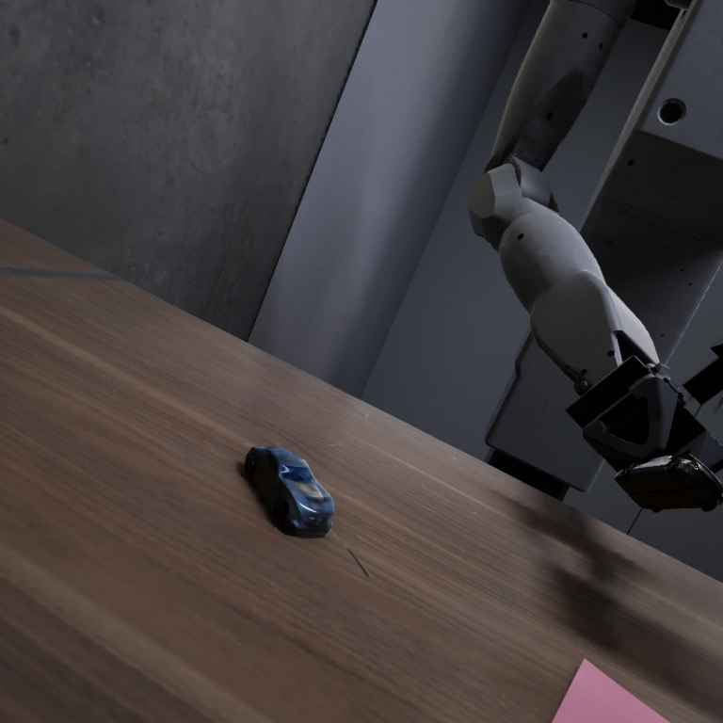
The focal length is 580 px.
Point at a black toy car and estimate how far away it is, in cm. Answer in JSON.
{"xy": [671, 481], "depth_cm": 32.0}
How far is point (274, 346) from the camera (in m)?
1.742
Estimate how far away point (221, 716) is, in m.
0.174
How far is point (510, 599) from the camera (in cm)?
31.6
